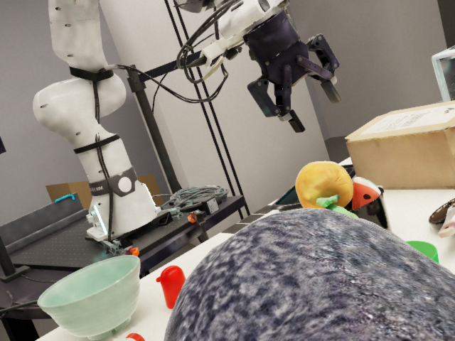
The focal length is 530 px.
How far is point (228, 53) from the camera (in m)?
0.822
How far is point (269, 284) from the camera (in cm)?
38.3
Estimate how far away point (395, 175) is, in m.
1.019
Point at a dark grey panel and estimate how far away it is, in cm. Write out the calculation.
Position in the image: (12, 235)
Opposite edges: (37, 209), (49, 234)
Apparent span = √((49 - 37)² + (234 - 209)²) = 28 px
Real span ≈ 9.6 cm
Depth = focal length × real span / apparent span = 530 × 9.6 / 28 = 181.7 cm
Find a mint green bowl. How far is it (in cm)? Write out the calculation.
Position in the image: (110, 287)
Opposite edges: (55, 322), (139, 280)
Apparent span = √((139 - 55)² + (322 - 280)²) = 94 px
Real span ≈ 13.7 cm
Depth = focal length × real span / apparent span = 530 × 13.7 / 94 = 77.2 cm
